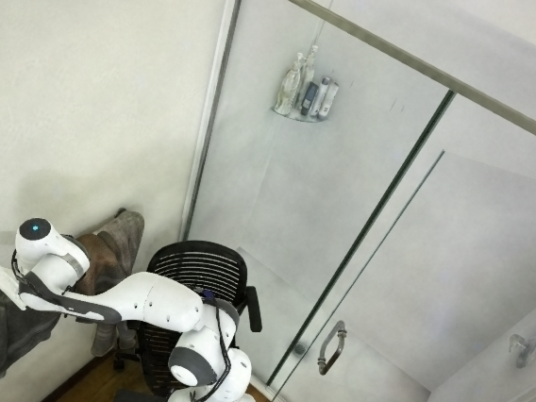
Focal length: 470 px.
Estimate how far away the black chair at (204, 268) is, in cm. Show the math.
Real size ≈ 49.8 cm
Edge pixels: (165, 246), (258, 299)
Size in pixels = √((258 − 165)² + (299 − 246)²) = 107 px
Depth = focal length × real size / size in pixels = 470 × 49.8 / 107 = 218.7 cm
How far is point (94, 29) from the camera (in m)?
1.162
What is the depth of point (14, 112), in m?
1.118
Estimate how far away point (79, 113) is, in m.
1.292
